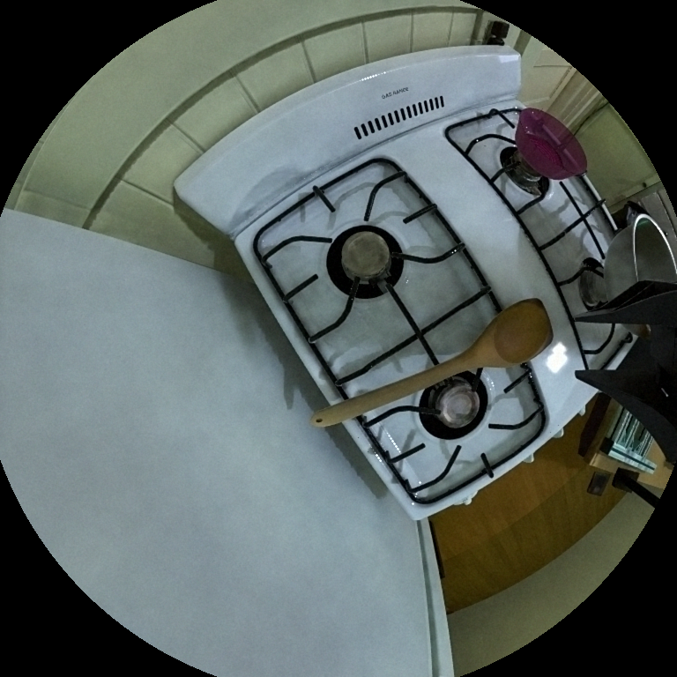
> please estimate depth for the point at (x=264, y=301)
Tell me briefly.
Somewhere near 47.2 cm.
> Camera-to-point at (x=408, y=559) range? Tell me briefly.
Estimated at 28.5 cm.
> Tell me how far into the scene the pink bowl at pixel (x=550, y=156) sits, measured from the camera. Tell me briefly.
20.2 cm.
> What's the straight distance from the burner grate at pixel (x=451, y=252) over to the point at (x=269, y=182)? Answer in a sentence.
It comes to 23.7 cm.
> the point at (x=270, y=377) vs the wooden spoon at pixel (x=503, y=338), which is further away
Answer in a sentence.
That would be the point at (x=270, y=377).
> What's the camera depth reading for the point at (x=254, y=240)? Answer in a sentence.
It's roughly 30.7 cm from the lens.
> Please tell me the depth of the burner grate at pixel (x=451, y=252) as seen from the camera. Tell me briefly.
Looks like 24.4 cm.
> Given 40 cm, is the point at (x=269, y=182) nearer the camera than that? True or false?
True.
